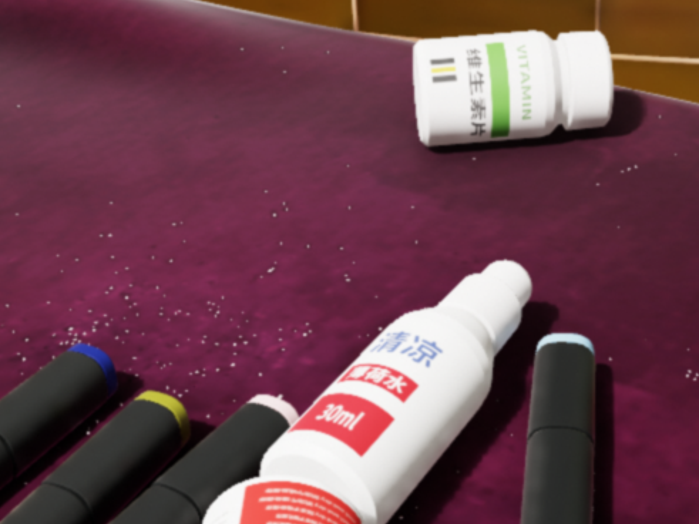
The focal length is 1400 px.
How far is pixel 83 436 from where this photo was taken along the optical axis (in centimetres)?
33.6

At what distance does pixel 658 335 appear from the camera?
0.355m

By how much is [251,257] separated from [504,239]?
0.239 ft

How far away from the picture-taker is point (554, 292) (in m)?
0.376

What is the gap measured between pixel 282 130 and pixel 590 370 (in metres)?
0.185

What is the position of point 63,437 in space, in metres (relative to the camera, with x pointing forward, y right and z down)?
(0.336, -0.069, 0.042)

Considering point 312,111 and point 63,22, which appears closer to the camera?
point 312,111

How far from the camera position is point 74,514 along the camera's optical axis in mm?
293

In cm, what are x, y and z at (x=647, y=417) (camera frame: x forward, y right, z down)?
(32.7, 7.0, 3.6)

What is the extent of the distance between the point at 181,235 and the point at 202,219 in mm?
10

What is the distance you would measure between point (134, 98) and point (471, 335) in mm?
228

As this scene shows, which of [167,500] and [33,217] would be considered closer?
[167,500]

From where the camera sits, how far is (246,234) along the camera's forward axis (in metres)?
0.415

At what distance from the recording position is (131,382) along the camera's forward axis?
0.354 metres

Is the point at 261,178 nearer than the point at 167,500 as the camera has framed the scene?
No

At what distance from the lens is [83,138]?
480 mm

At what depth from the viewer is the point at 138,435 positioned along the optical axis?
31.2cm

